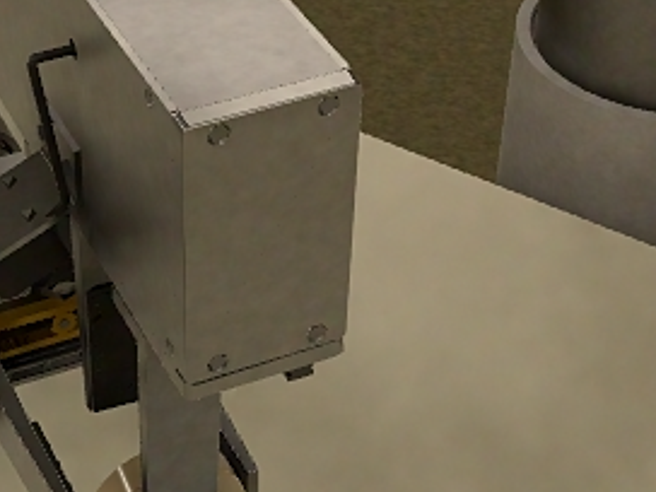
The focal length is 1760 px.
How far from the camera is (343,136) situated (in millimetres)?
401

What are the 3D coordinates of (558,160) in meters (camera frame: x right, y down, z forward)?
(0.118, -0.044, 0.930)

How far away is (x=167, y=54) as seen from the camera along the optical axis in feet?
1.31

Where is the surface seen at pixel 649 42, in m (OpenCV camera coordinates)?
(0.153, -0.098, 0.872)

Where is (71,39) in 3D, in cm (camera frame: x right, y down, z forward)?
(-6.4, -5.2, 44.0)

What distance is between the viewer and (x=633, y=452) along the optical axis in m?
0.76

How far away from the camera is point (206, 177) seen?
1.276 ft

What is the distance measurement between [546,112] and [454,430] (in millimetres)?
222

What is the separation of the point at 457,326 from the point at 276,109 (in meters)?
0.44

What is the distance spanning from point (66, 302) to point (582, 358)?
27.3 cm

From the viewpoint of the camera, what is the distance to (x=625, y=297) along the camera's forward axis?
0.84 meters

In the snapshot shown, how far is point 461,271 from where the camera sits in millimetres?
849

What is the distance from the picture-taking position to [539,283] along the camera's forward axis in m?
0.84

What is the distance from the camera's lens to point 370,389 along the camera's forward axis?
0.78 m

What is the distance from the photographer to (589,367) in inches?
31.53
